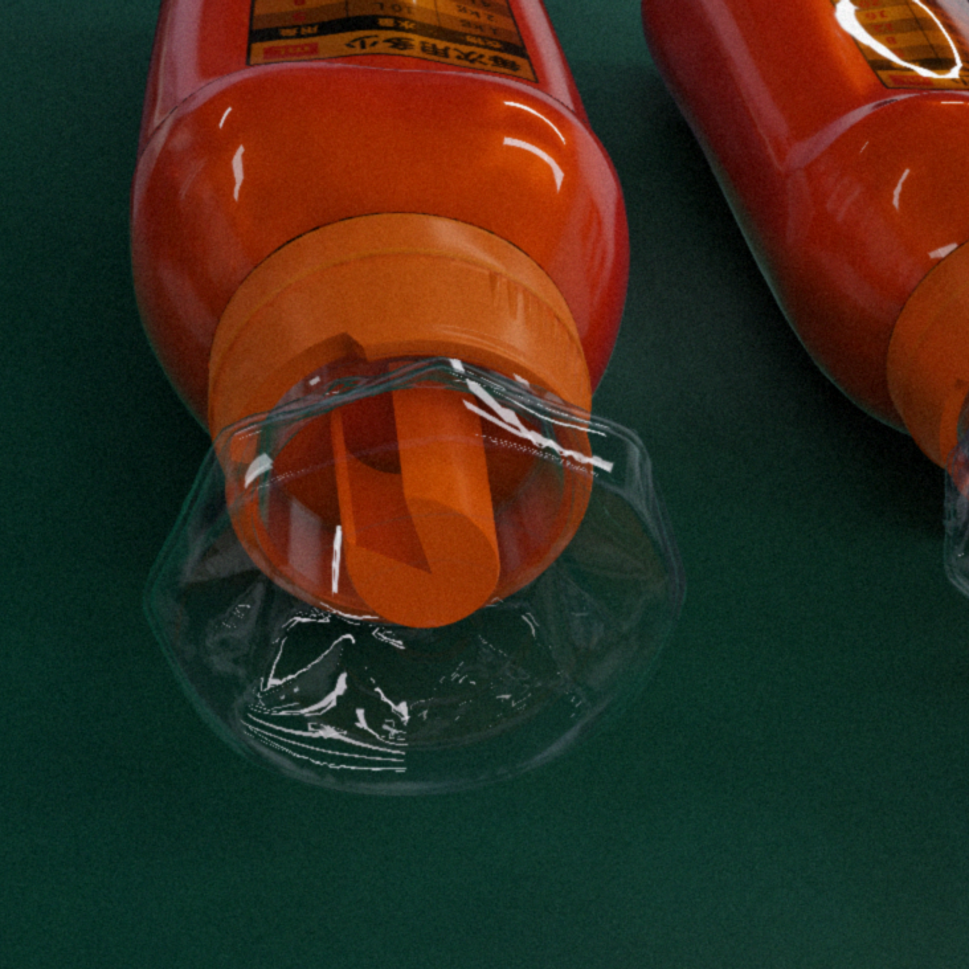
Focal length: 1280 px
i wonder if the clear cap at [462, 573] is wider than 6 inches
No.

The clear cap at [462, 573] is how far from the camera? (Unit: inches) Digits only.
5.9

